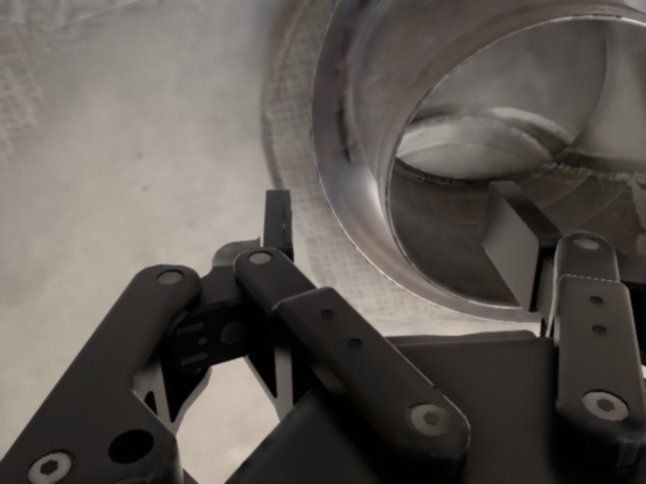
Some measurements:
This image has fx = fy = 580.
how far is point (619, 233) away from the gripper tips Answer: about 13 cm
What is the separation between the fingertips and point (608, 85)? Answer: about 18 cm
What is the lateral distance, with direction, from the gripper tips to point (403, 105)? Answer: right 1 cm
